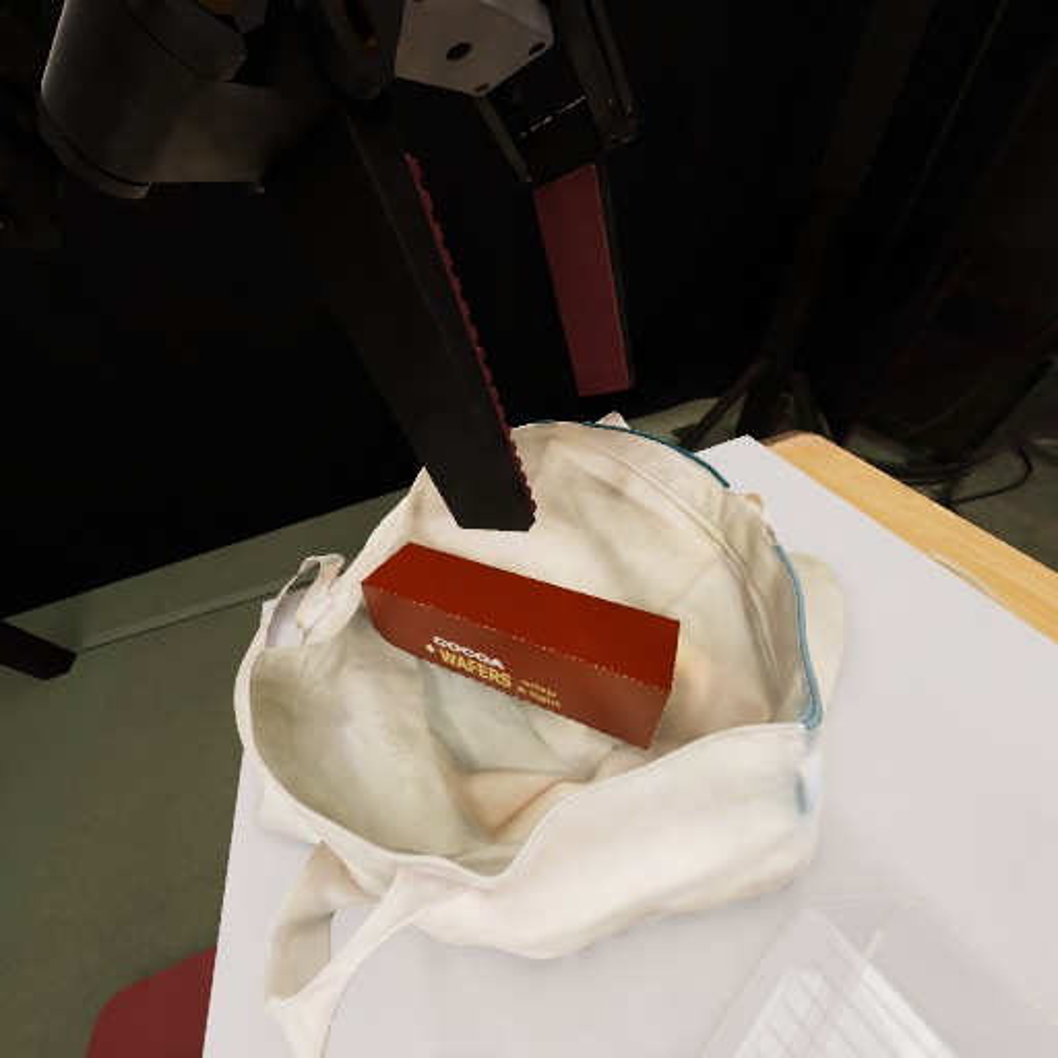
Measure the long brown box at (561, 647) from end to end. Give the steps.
Physical size ≈ 17.8 cm
Edges: (368, 575), (671, 689)
Size in the image = sqrt((671 - 368)^2 + (689 - 575)^2) = 324 px
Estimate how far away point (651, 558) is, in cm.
25.1
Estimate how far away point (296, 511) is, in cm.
136.2
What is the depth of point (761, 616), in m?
0.18
